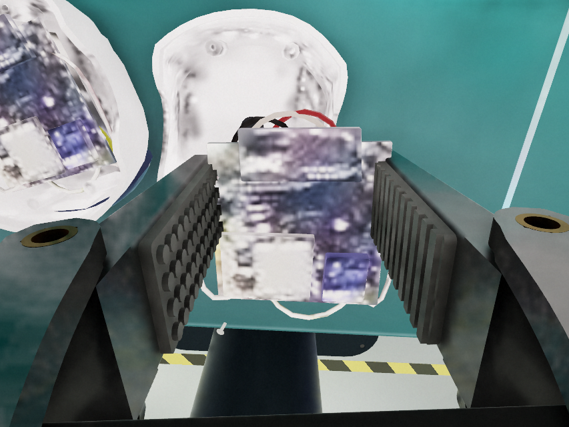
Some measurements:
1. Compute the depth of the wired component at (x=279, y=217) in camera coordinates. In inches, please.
4.1 inches
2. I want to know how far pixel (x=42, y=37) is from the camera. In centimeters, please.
12.5 centimeters
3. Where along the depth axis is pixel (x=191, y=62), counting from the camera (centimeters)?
14.8 centimeters
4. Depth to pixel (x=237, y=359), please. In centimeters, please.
41.5 centimeters
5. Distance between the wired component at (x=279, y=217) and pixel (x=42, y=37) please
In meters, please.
0.103 meters
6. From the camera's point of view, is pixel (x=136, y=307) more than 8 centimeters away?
no
